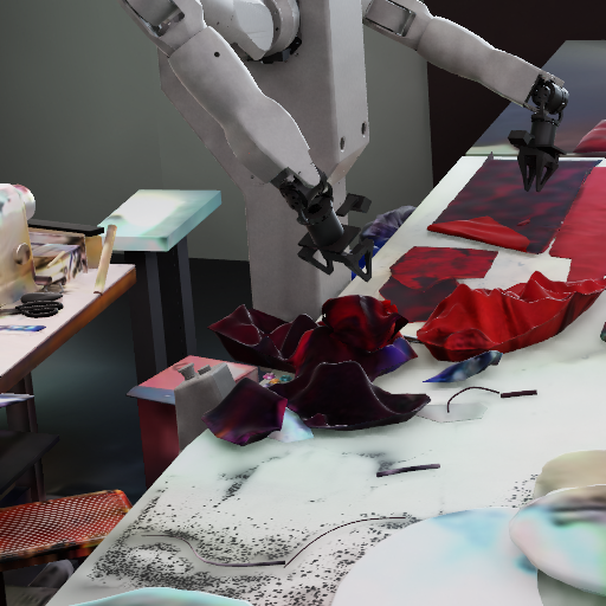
which of the grey paper located at 437,413 and the point at 143,252 does the camera see from farther away
Format: JSON
Answer: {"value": "point at 143,252"}
Can you tell me which is farther away, the small dark maroon offcut located at 243,420 or the point at 10,456? Format: JSON
Answer: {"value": "point at 10,456"}
Distance, the grey paper located at 437,413 to the point at 10,456? I need it in m. Format: JSON
Answer: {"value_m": 1.61}
